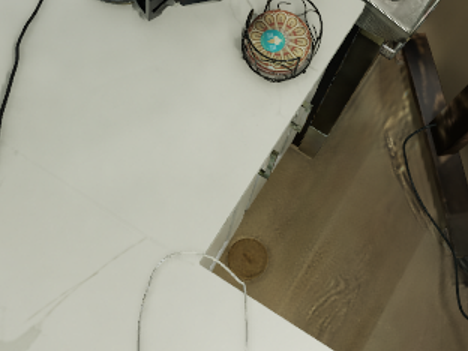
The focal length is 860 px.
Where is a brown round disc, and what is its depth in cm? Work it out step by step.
Location: (243, 266)
Opposite edges: (248, 238), (248, 280)
Size in pixels = 280 - 238 = 42 px
Physical size ≈ 10.2 cm
Depth = focal length × physical size / size in pixels = 860 × 10.2 / 42 = 208.9 cm
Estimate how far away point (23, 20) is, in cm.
132.9
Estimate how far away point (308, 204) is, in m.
2.221
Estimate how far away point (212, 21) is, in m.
1.369
